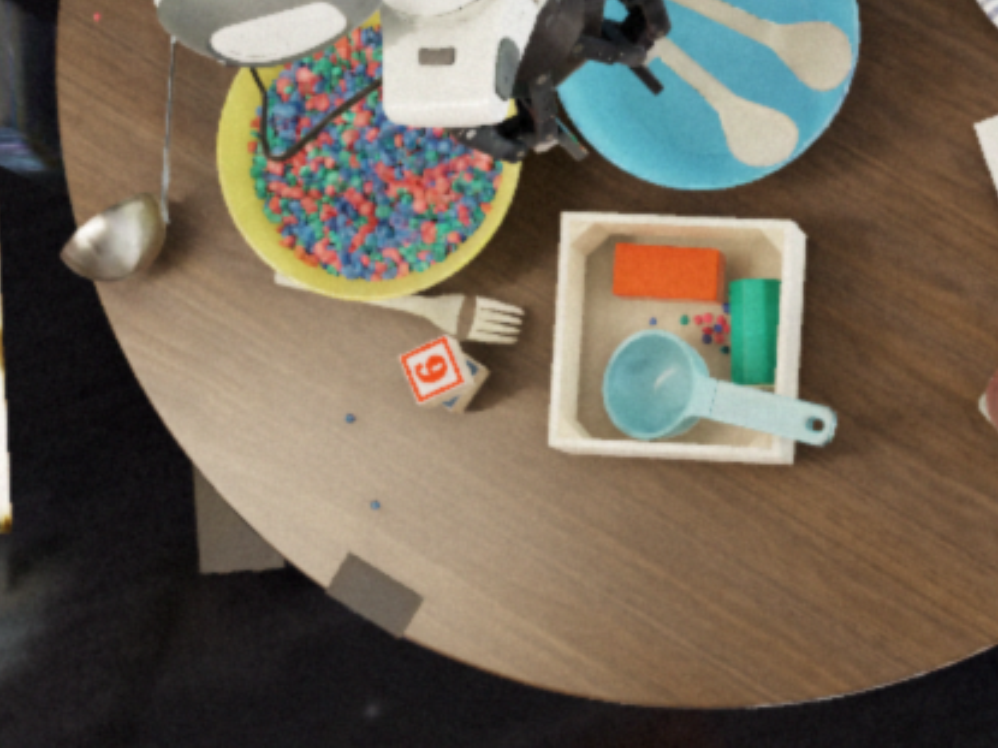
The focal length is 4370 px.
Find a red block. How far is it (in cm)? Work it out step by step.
Pixel: (674, 280)
Endpoints: (613, 271), (723, 277)
Size in pixels = √((723 − 613)² + (277 − 271)²) = 110 px
True size ≈ 6.2 cm
Distance from the camera = focal length × true size ÷ size in pixels = 4370 × 6.2 ÷ 110 = 246.3 cm
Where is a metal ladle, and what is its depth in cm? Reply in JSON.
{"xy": [131, 222], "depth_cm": 248.7}
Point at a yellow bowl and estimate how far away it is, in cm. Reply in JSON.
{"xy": [241, 200], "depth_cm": 248.1}
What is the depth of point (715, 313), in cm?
248.8
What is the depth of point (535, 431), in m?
2.50
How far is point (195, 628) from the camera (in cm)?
358.3
